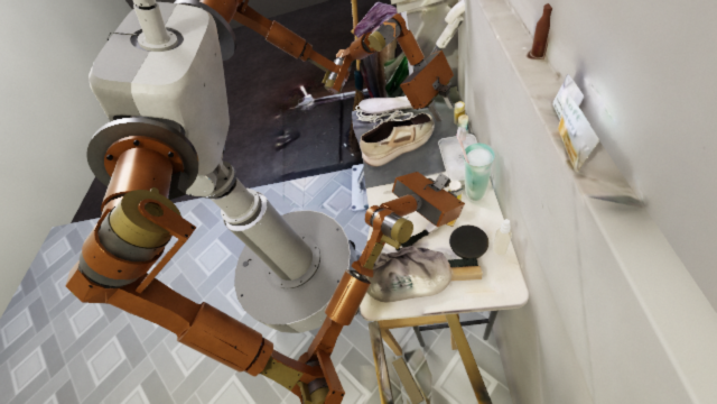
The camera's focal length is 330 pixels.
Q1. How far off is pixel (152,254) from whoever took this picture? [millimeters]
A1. 433mm

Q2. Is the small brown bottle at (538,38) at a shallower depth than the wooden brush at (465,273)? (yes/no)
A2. yes

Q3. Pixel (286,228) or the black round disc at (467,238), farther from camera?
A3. pixel (286,228)

